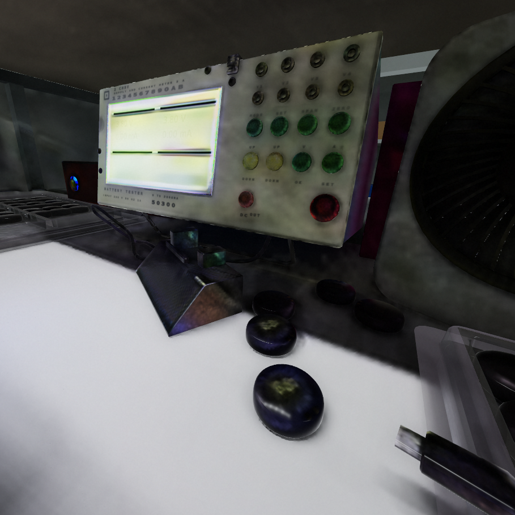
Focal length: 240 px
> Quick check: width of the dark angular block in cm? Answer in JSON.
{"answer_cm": 6.7}
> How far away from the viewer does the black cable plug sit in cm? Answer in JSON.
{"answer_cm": 5.7}
